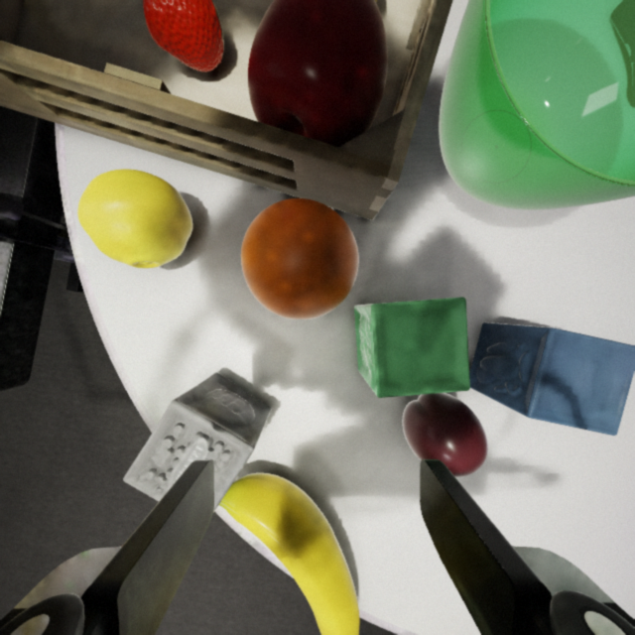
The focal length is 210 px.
Measured point to point, the orange fruit located at [299, 252] and the green block located at [435, 359] are 0.097 meters apart.
The distance from the camera to the yellow banana located at [304, 540] is 0.144 meters.
The estimated depth of the yellow fruit located at [141, 237] from the camera is 0.125 meters.
